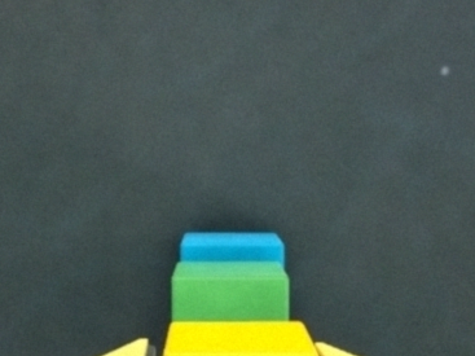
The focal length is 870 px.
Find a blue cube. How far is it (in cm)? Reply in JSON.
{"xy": [267, 245], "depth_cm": 25.3}
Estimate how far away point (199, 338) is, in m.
0.180
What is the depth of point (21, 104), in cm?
28.1
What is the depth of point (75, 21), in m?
0.280
